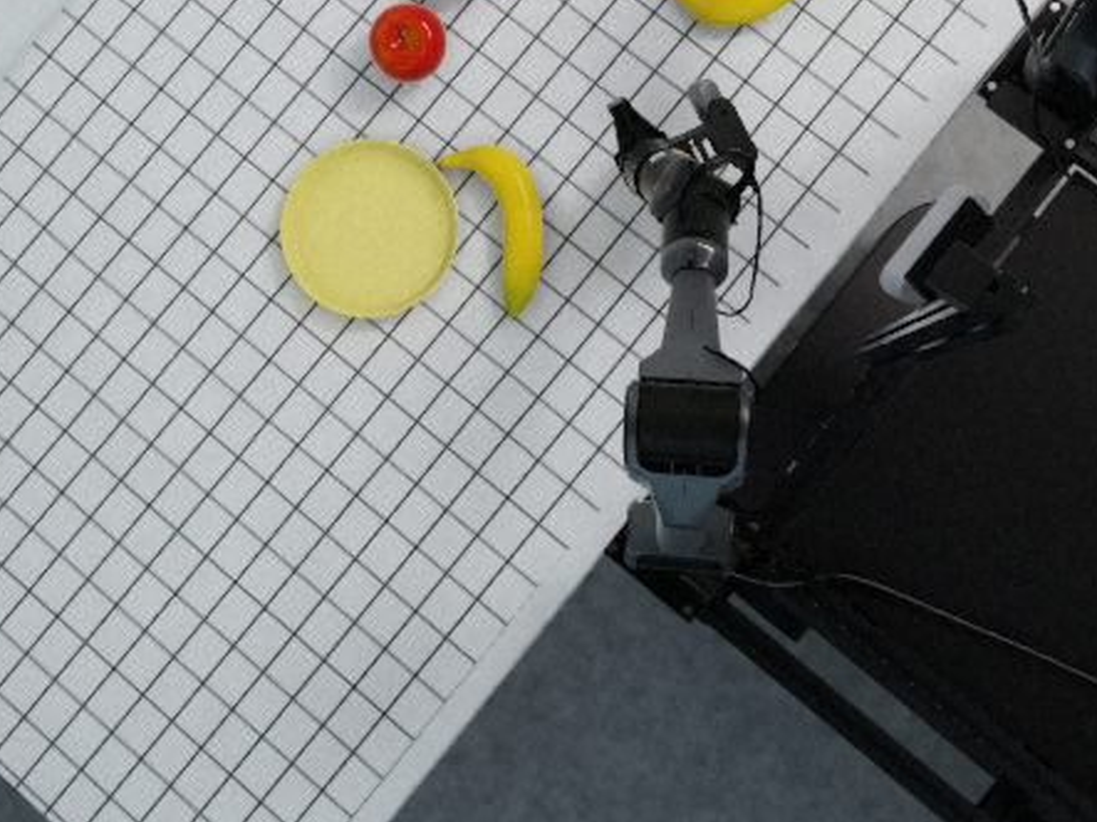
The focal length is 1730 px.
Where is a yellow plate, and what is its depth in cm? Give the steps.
Pixel: (365, 216)
Endpoints: (279, 227), (457, 227)
Apparent size = 457 − 279 = 178 px
Physical size ≈ 18.4 cm
Distance = focal length × physical size / apparent size = 1730 × 18.4 / 178 = 178.8 cm
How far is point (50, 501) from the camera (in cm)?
178.7
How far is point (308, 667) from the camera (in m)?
1.732
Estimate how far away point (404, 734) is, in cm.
171.1
